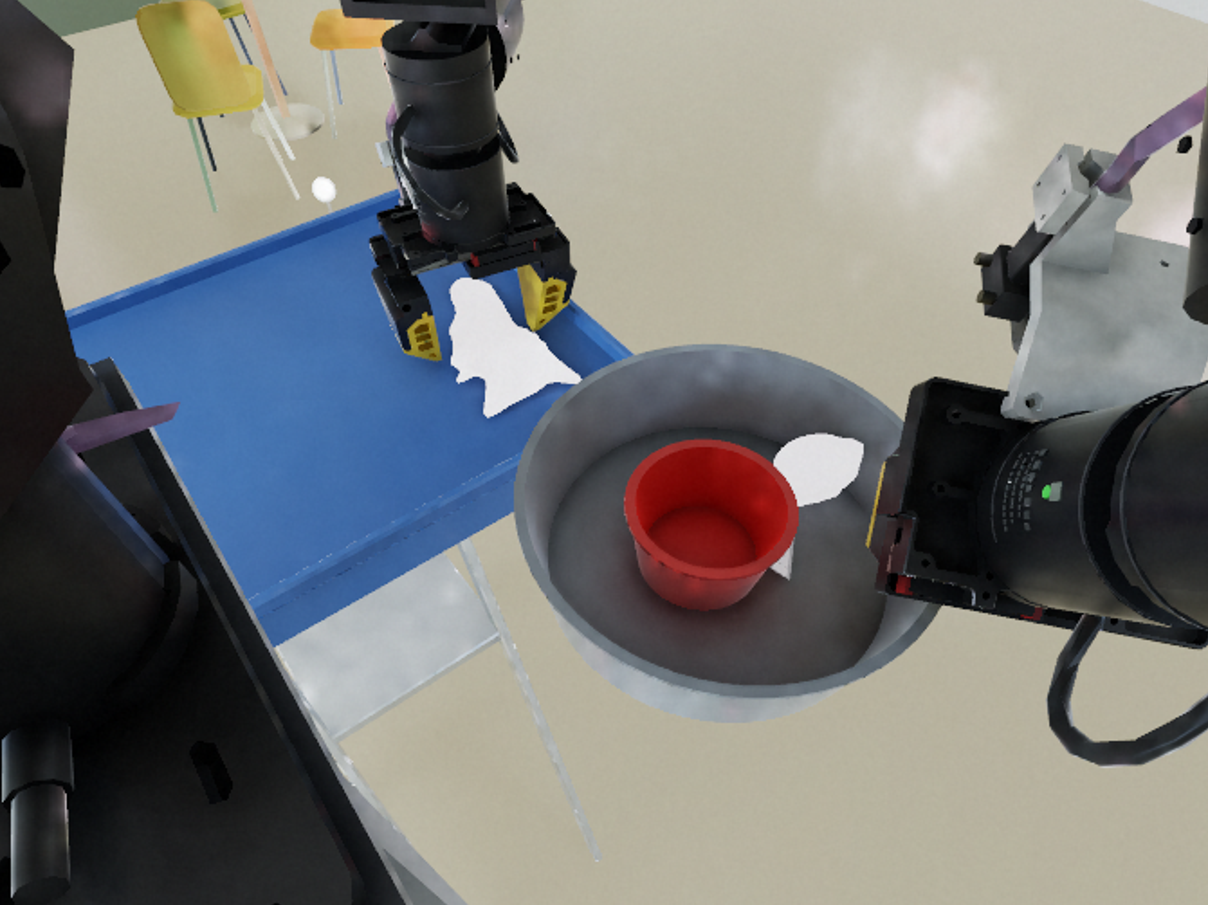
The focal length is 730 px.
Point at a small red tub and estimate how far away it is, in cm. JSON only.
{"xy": [673, 496], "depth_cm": 33.6}
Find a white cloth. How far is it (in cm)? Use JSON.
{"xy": [520, 375], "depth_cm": 52.7}
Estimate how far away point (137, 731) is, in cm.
15.9
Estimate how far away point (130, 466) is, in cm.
20.1
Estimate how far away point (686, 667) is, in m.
0.30
